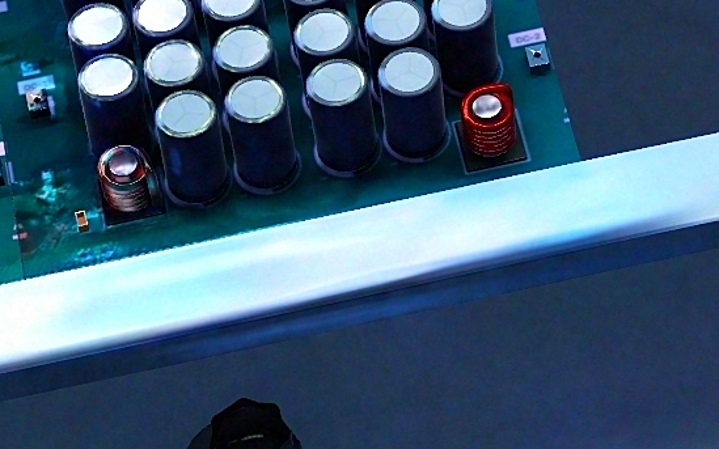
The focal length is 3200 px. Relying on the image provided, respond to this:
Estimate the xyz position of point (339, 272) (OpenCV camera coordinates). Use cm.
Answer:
(-1.1, 2.7, 179.5)

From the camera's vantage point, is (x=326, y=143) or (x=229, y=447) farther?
(x=229, y=447)

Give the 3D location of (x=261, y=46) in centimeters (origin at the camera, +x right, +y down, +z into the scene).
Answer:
(-5.6, -10.1, 181.1)

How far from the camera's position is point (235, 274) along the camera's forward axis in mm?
1800

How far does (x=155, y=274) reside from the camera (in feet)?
5.92

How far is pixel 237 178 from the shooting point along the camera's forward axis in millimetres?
1838

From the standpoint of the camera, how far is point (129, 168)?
180.5 cm

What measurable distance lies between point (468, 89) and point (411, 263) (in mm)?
121

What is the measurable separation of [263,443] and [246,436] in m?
0.01

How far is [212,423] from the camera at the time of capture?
8.175ft

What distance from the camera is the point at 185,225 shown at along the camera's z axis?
5.979ft

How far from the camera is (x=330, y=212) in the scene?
1818 mm

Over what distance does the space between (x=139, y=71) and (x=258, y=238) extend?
0.14 meters

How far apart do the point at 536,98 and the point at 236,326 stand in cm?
22.3

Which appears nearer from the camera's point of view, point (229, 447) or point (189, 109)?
point (189, 109)

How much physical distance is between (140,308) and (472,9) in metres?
0.25

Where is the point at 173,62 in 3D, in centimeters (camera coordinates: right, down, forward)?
(-10.5, -9.2, 181.1)

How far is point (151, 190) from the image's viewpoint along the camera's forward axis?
181.0 centimetres

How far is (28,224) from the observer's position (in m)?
1.83

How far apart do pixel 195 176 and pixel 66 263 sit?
0.294 ft

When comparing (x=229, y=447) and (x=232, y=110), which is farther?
(x=229, y=447)
